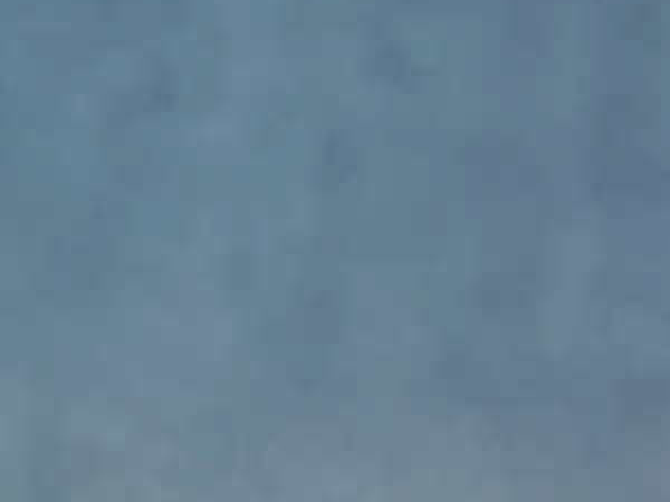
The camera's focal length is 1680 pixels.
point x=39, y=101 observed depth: 0.253 m.
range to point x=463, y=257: 0.240 m.
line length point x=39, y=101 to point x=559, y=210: 0.079 m.
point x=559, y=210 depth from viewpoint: 0.241 m.
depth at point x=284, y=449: 0.234 m.
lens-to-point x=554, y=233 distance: 0.240 m.
